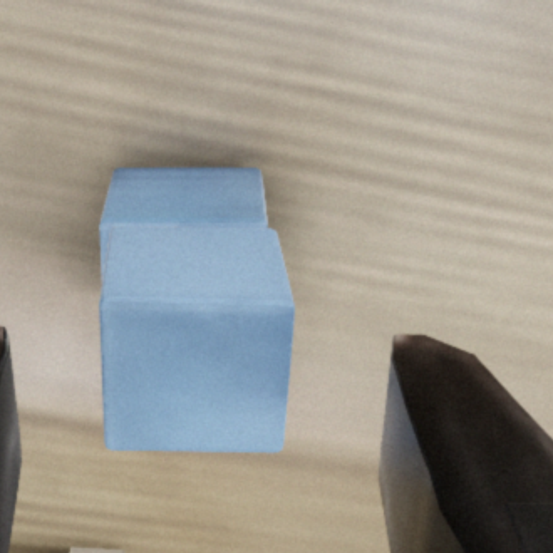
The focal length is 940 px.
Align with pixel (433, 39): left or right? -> For pixel (433, 39), it's right.
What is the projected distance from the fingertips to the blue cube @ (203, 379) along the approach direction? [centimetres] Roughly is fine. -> Estimated 1 centimetre.
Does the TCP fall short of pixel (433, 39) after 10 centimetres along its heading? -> no
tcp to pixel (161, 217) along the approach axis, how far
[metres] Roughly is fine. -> Looks like 0.04 metres.
